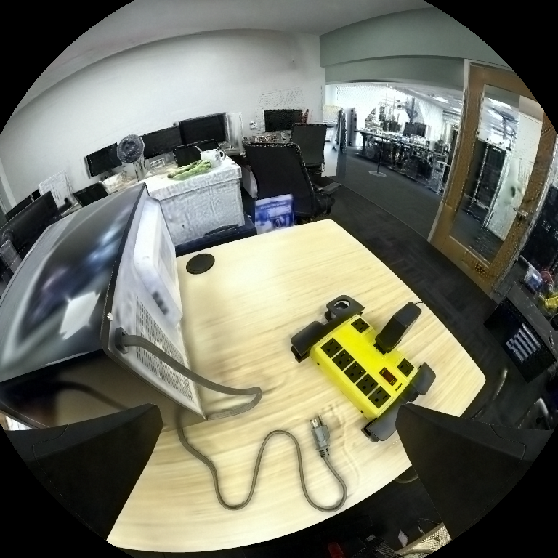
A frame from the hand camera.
Q: lateral offset of the grey power cord at (189, 374) from the end effector's fingertips.
1: left: 9.0 cm 2: right: 9.0 cm
1
Say whether the yellow power strip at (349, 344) is left of the gripper.
1: Yes 2: No
2
From the jaws, how far left or right is the black power adapter at (396, 324)?
1: right: 17.5 cm 2: left: 17.5 cm
1
Is the surface at (90, 365) further left than the gripper is?
1: No 2: Yes
2
alignment move for the surface at (68, 317)?
1: left: 17.8 cm / up: 1.9 cm 2: right: 17.8 cm / up: 1.9 cm
1
